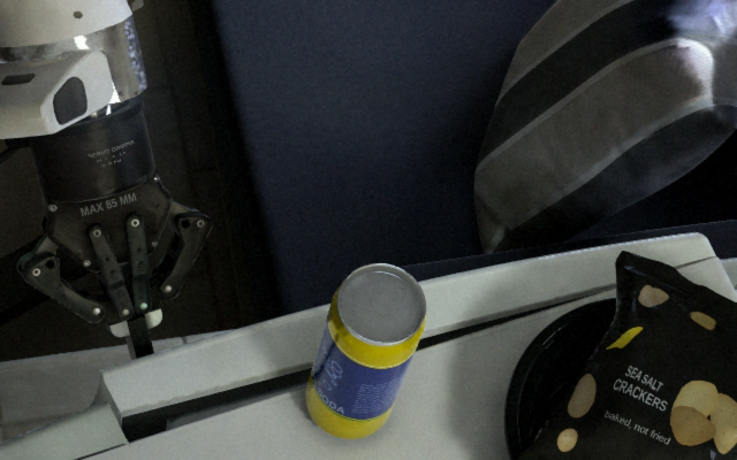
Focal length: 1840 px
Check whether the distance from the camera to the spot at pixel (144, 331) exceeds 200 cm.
no
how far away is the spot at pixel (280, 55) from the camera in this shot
223 cm
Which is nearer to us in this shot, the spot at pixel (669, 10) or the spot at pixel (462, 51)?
the spot at pixel (669, 10)
